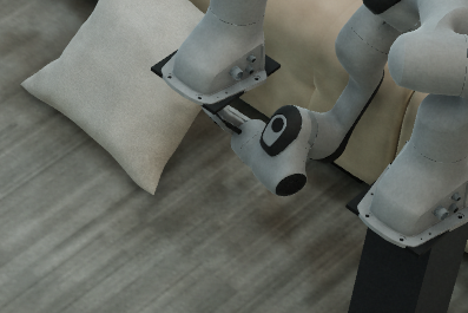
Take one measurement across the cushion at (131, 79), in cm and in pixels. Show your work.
Actual span ≈ 36.6 cm
Edges: (90, 135), (190, 2)
Apparent span = sqrt((190 - 90)^2 + (135 - 2)^2) = 166 px
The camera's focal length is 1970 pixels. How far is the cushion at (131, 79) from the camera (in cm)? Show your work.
Distance from the camera = focal length * actual span / apparent span = 1970 * 36.6 / 166 = 434.3 cm
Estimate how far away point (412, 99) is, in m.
4.046
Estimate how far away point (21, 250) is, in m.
4.147
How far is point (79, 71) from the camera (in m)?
4.368
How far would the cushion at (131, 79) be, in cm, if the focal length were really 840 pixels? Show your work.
Distance from the camera = focal length * actual span / apparent span = 840 * 36.6 / 166 = 185.2 cm
